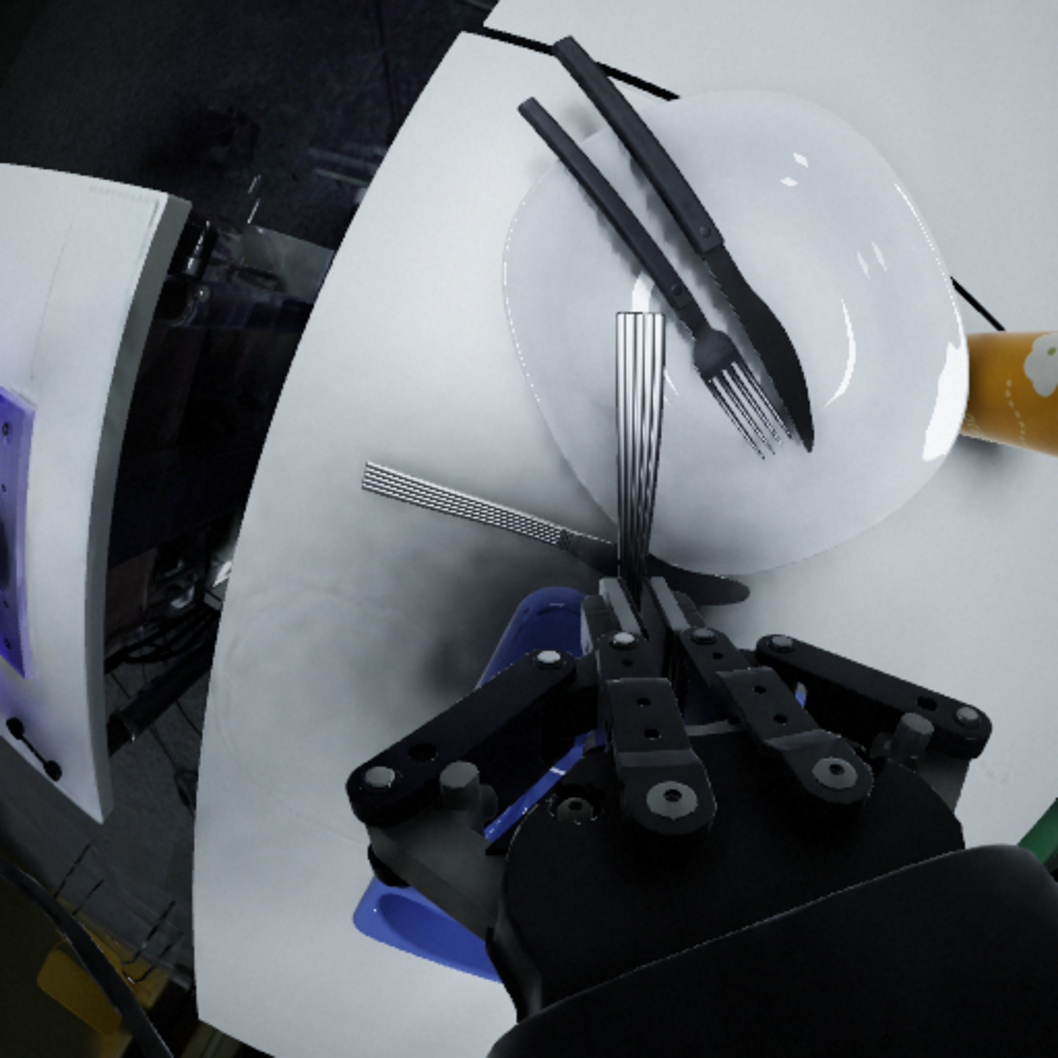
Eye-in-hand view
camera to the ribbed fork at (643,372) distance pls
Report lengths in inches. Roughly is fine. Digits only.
6

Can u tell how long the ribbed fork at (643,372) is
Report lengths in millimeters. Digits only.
83

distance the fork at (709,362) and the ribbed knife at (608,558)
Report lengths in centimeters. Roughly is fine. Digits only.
11

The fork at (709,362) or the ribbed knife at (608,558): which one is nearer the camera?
fork

